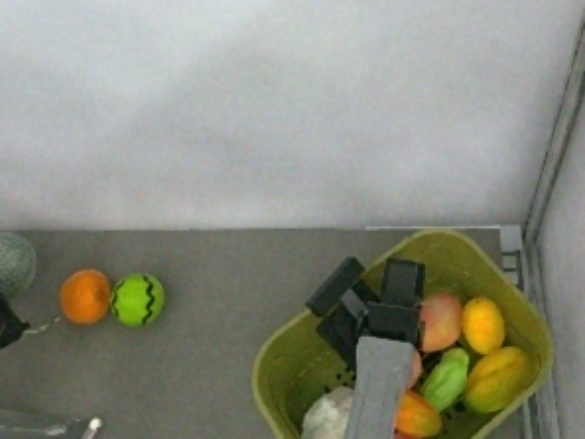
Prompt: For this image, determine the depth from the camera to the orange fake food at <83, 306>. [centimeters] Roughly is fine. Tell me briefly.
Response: 118 cm, roughly.

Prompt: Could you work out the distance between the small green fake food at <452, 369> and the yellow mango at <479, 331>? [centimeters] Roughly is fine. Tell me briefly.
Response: About 7 cm apart.

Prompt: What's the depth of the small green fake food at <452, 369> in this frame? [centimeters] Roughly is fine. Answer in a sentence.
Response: I'd say 100 cm.

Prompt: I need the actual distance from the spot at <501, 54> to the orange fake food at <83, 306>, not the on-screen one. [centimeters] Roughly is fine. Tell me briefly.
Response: About 79 cm apart.

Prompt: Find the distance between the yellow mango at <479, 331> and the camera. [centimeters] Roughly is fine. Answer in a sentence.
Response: The depth is 101 cm.

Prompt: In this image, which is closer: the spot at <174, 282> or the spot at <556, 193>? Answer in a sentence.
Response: The nearer one is the spot at <556, 193>.

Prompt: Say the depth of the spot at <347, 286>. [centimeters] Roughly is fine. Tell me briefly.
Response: Close to 93 cm.

